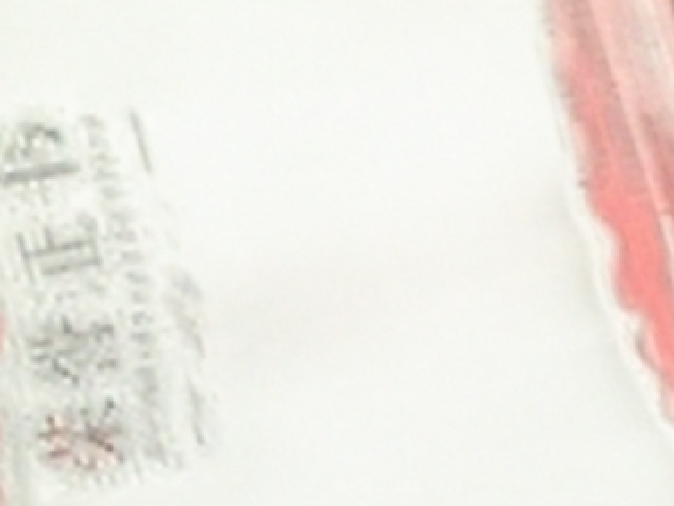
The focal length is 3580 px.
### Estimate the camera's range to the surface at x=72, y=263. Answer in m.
approximately 0.765 m

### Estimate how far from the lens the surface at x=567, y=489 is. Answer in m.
approximately 0.778 m

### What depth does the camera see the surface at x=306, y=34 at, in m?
approximately 0.795 m

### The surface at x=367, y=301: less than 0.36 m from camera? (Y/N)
N

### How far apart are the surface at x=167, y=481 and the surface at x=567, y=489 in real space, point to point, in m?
approximately 0.089 m

